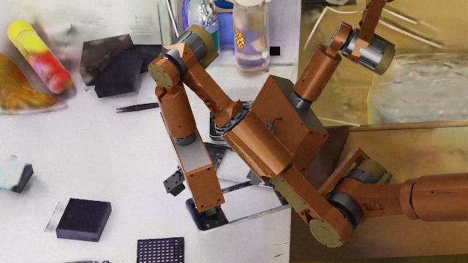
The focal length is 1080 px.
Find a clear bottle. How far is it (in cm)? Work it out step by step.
Pixel: (257, 58)
Edges: (234, 35), (268, 35)
Size in pixels = 268 - 234 = 34 px
Real size ~ 6.8 cm
Depth = focal length * real size / size in pixels = 1080 * 6.8 / 34 = 216.0 cm
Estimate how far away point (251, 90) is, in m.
2.131
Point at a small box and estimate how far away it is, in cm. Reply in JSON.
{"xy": [19, 174], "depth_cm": 193.7}
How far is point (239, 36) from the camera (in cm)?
212.8
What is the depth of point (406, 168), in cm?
211.5
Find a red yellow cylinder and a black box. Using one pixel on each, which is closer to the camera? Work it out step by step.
Red yellow cylinder: pixel (43, 66), depth ~ 214.8 cm
Black box: pixel (74, 220), depth ~ 184.5 cm
Depths: 184.5 < 214.8
Answer: black box
